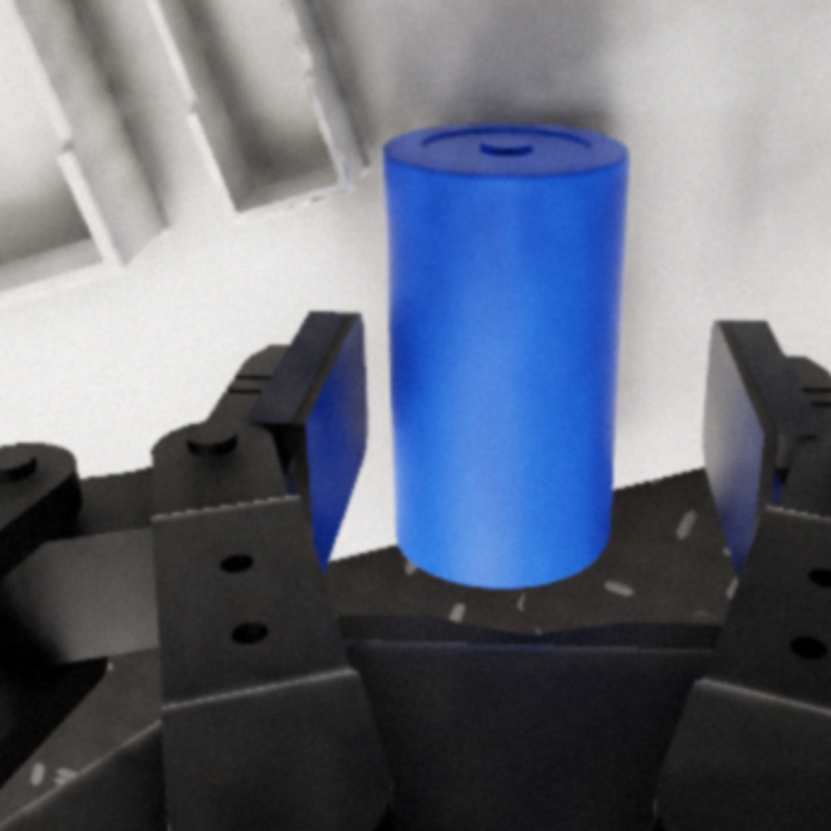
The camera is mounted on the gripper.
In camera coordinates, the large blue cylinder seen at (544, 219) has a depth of 13.8 cm.
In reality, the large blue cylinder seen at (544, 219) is 3.2 cm wide.
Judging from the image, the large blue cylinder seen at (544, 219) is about 6.5 cm long.
